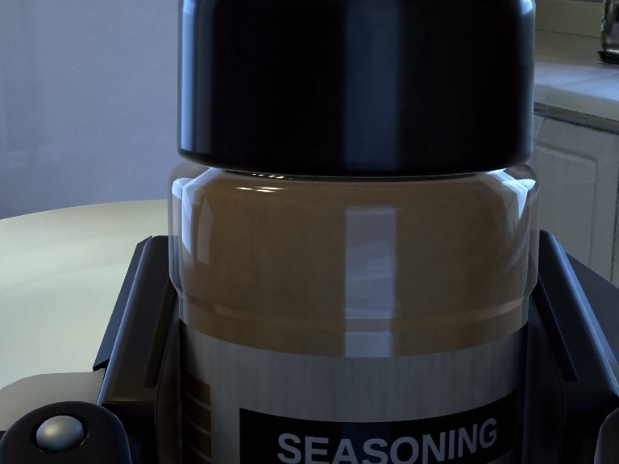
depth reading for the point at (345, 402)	10.2 cm
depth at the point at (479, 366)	10.6 cm
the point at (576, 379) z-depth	10.0 cm
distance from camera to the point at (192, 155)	10.8 cm
